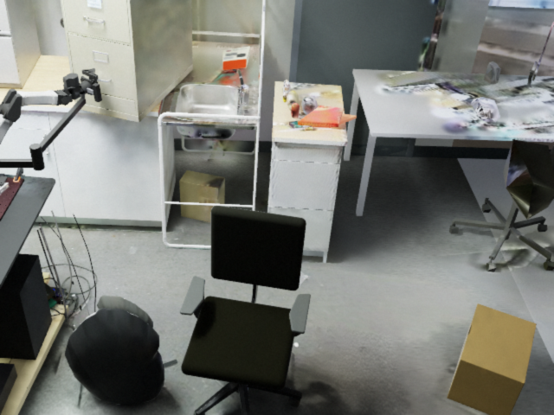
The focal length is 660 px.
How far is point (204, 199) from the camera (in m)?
4.20
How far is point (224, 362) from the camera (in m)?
2.80
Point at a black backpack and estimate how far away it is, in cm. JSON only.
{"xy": [106, 350], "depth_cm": 292.0}
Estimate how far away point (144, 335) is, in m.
2.93
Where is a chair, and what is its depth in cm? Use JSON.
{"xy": [267, 260], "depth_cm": 297.2}
